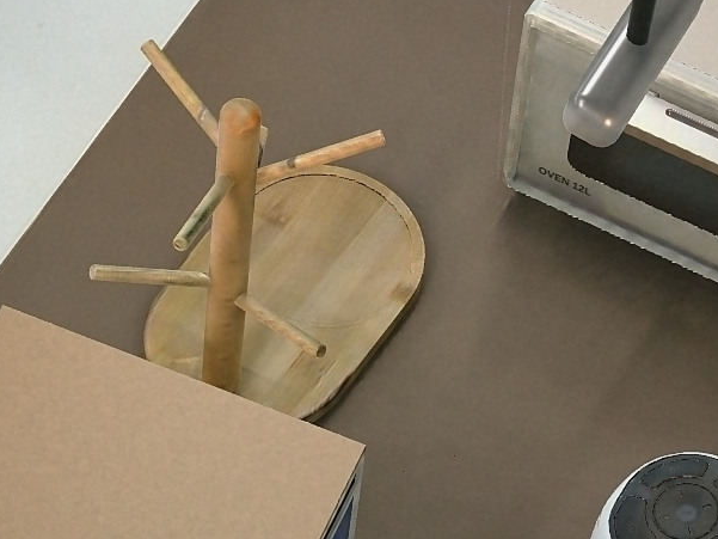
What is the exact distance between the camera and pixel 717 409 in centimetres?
269.4

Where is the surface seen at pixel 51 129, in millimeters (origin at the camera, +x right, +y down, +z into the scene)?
(-203, -93, 2782)

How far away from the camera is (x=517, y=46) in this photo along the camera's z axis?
285.3 cm

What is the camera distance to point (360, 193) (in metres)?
2.757

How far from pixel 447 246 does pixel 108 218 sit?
223mm

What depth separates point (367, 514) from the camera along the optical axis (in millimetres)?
2632

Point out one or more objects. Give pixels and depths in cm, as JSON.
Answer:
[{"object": "wooden mug tree", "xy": [281, 227], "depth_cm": 273.7}]

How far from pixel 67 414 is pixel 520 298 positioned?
45.8 centimetres

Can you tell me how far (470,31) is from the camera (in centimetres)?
285.7

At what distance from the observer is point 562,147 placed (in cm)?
269.8

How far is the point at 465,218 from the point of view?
9.080 ft

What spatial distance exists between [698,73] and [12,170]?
47.2 cm

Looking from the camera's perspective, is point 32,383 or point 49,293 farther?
point 49,293

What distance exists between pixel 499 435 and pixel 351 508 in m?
0.284

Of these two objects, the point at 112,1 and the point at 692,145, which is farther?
the point at 112,1

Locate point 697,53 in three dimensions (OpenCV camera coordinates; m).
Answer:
(0.209, -0.134, 2.600)

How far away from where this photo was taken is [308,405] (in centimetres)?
265.9
